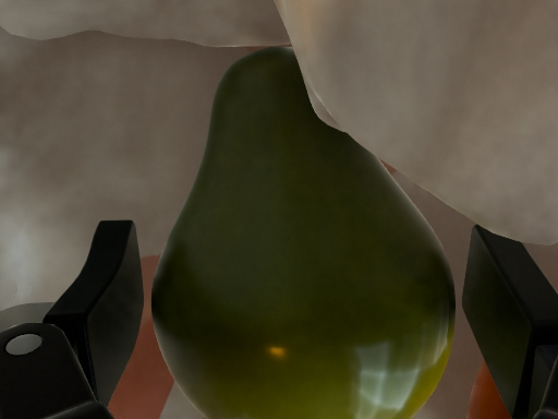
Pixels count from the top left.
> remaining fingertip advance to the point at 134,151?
0.025 m
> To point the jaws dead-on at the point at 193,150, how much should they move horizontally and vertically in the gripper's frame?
left 0.026 m, up 0.014 m
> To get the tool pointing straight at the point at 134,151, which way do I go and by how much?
left 0.041 m, up 0.014 m
